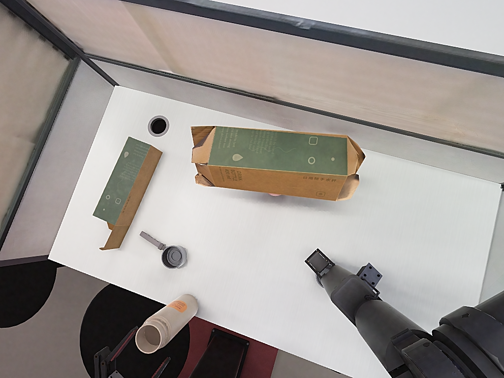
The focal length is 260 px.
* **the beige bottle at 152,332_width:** 58mm.
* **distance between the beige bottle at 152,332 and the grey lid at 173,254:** 181mm.
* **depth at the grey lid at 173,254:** 638mm.
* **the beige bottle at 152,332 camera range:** 500mm.
